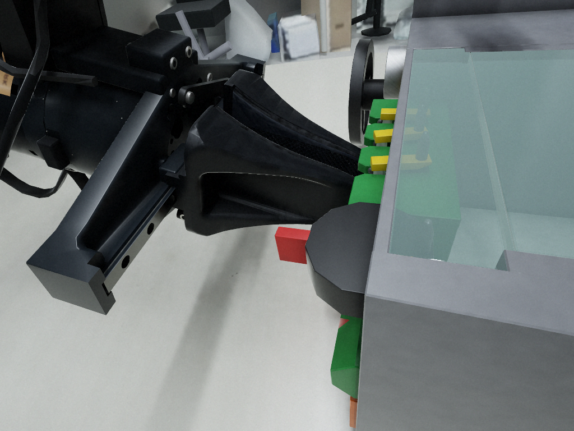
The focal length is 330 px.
Compute the depth of the spot at pixel <271, 389> in camera coordinates.
Options: 16.4 cm | 34.9 cm
16.4 cm

Which lies at the greater depth: the spot at pixel <80, 59> or the spot at pixel <301, 407>?
Options: the spot at pixel <80, 59> | the spot at pixel <301, 407>
the spot at pixel <301, 407>

What's the depth of the spot at pixel <402, 101> in this frame?
Options: 3.1 cm | 6.9 cm | 10.3 cm | 4.6 cm
10.3 cm

Would you say the spot at pixel <161, 285> sits under 44 cm away from the camera?
Options: No | Yes
Yes

Of the spot at pixel <216, 348> and the spot at pixel <59, 241>, which is a longer way from the camera?
Options: the spot at pixel <216, 348> | the spot at pixel <59, 241>
the spot at pixel <216, 348>

Work out how far the spot at pixel <80, 59> is from the spot at pixel <271, 389>.
Options: 7.9 cm | 16.5 cm | 3.8 cm | 34.2 cm
16.5 cm

